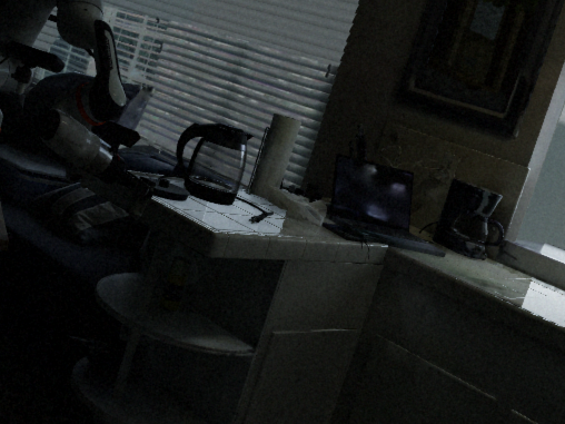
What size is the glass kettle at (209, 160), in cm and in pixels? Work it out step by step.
Real size ≈ 23.1 cm
Edges: (200, 199), (219, 122)
Size in pixels = √((219 - 200)² + (199 - 122)²) = 79 px
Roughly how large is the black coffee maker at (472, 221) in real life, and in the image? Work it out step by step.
Real size ≈ 24.8 cm
Edges: (461, 254), (485, 188)
Size in pixels = √((485 - 461)² + (254 - 188)²) = 70 px
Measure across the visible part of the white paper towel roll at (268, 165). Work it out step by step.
Real size ≈ 28.8 cm
Edges: (257, 197), (287, 117)
Size in pixels = √((287 - 257)² + (197 - 117)²) = 85 px
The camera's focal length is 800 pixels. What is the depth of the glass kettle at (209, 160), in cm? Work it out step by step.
Depth = focal length × real size / size in pixels = 800 × 23.1 / 79 = 233.9 cm
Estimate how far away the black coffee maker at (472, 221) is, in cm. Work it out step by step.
Depth = focal length × real size / size in pixels = 800 × 24.8 / 70 = 283.4 cm
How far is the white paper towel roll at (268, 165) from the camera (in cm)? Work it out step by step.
Depth = focal length × real size / size in pixels = 800 × 28.8 / 85 = 271.1 cm
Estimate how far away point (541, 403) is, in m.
2.159
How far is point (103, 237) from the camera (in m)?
3.296
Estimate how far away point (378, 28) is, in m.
3.361
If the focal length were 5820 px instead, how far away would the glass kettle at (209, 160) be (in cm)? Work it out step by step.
Depth = focal length × real size / size in pixels = 5820 × 23.1 / 79 = 1701.8 cm
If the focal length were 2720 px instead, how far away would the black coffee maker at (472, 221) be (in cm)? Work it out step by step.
Depth = focal length × real size / size in pixels = 2720 × 24.8 / 70 = 963.7 cm
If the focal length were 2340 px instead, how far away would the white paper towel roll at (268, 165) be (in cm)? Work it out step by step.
Depth = focal length × real size / size in pixels = 2340 × 28.8 / 85 = 792.8 cm
